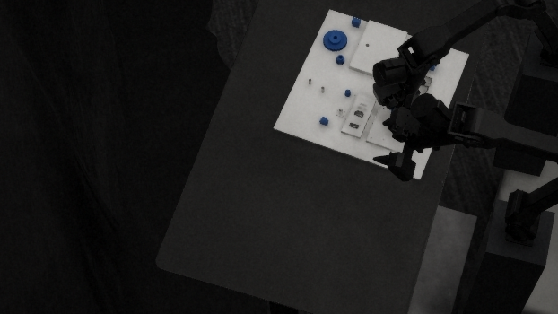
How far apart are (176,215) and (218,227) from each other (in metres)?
0.11

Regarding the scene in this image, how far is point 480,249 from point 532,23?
120.8 centimetres

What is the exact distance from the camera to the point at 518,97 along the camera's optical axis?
109.25 inches

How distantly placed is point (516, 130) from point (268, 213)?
0.68 m

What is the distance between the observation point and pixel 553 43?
100.61 inches

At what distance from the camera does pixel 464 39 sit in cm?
273.0

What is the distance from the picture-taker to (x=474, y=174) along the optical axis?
337.7cm

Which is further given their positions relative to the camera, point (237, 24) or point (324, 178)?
point (237, 24)

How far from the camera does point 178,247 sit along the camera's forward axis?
249.2cm

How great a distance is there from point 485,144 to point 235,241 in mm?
682

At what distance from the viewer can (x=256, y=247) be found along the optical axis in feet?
8.15

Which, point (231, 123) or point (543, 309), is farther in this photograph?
point (543, 309)

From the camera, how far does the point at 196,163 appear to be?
2.59 m

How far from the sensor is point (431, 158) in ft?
8.45

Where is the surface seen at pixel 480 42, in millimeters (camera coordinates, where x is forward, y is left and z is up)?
(2724, -520, 295)

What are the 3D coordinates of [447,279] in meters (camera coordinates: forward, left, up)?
(3.161, -0.504, -0.367)

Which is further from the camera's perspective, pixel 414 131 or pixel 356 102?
pixel 356 102
